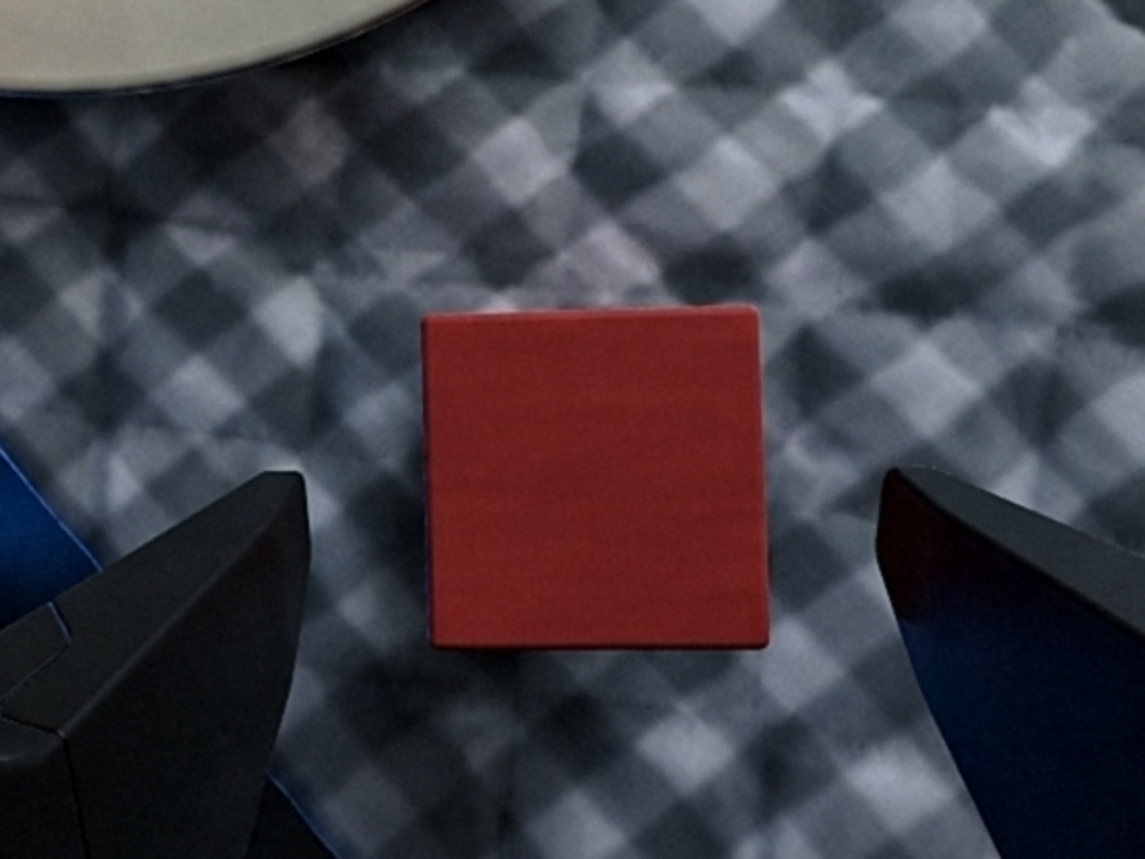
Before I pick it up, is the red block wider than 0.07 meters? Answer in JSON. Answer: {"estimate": false}
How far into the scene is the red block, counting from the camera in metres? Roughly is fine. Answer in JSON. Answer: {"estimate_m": 0.10}
